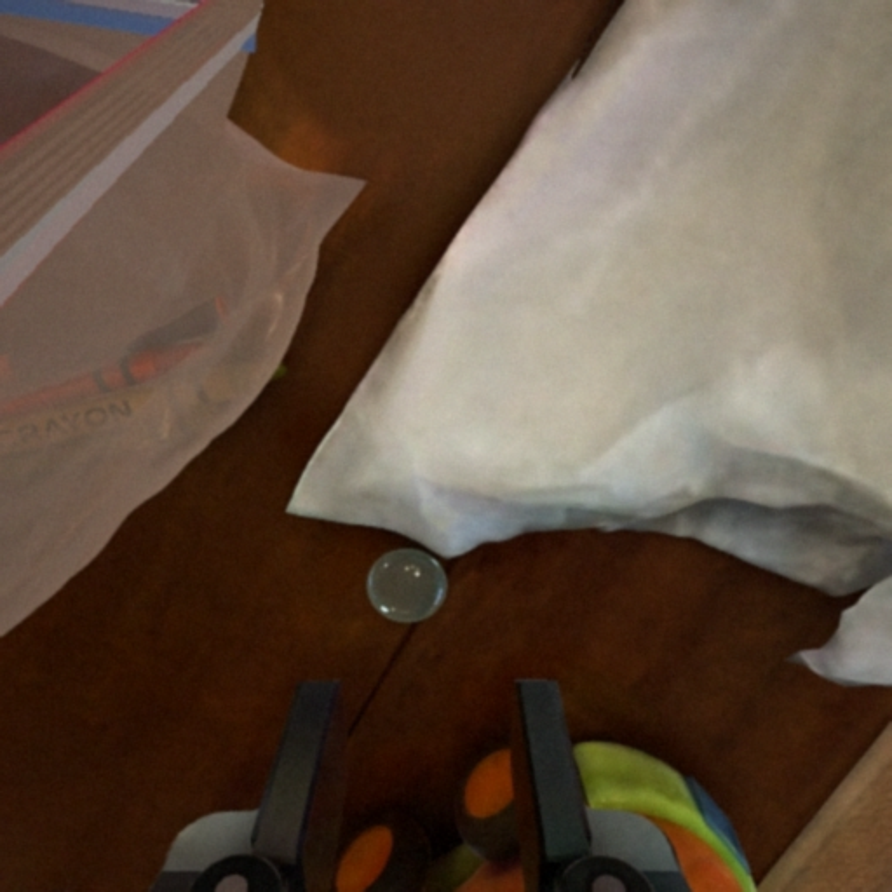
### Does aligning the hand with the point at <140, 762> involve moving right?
No

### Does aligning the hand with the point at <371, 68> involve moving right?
No

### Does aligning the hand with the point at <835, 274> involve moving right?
Yes

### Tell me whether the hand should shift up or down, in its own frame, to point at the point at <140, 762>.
Down

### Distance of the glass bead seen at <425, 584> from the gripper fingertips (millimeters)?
Approximately 48 millimeters

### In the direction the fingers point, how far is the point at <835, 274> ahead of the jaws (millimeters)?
Approximately 27 millimeters

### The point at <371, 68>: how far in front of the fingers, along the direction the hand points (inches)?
Approximately 2.4 inches

